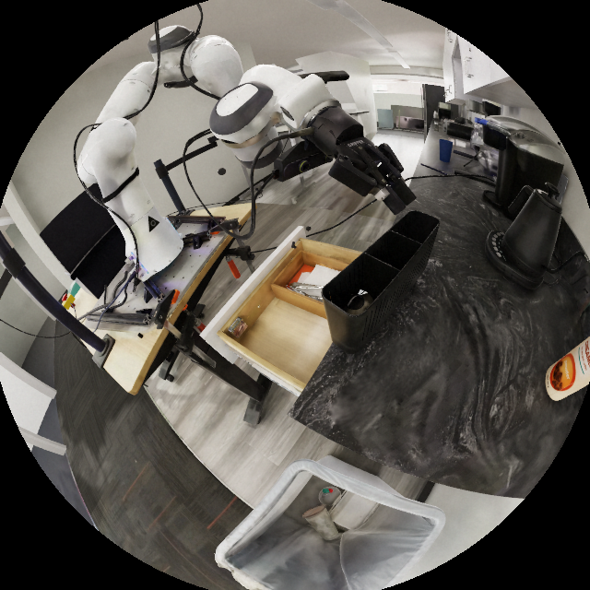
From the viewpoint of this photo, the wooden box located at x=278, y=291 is 565 millimeters away.
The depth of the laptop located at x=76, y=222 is 421 millimeters.
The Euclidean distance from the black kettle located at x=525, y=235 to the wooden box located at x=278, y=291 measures 621 millimeters.
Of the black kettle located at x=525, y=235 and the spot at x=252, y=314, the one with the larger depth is the spot at x=252, y=314.
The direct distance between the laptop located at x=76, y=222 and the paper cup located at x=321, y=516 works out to 1330 millimeters.
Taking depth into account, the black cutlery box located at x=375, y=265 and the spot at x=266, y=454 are 1108 millimeters apart.
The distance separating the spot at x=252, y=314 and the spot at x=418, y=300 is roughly 399 millimeters.
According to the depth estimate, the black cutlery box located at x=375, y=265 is 272 millimeters from the camera.
